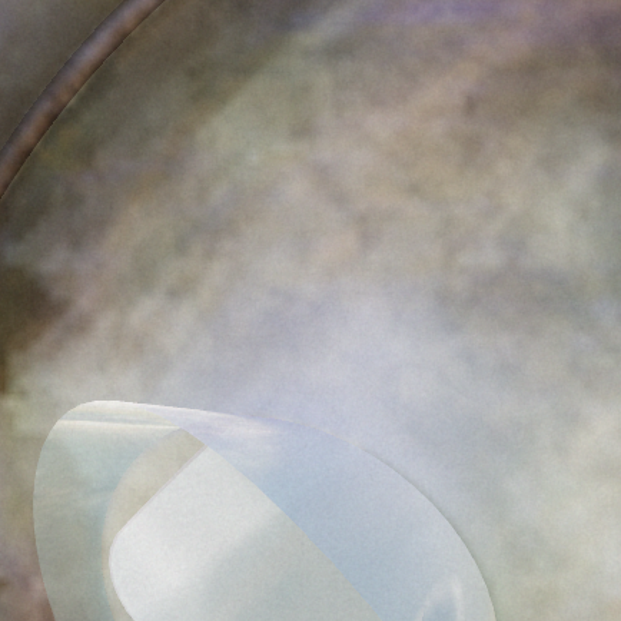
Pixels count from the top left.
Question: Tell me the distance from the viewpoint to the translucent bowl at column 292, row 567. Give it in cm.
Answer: 11.6cm

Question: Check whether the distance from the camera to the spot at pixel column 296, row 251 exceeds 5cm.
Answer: Yes

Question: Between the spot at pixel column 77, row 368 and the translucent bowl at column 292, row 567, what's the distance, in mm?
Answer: 79mm

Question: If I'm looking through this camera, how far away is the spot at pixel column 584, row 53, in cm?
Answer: 9.3cm

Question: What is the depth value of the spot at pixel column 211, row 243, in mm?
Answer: 121mm

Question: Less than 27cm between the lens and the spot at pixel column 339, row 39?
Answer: Yes

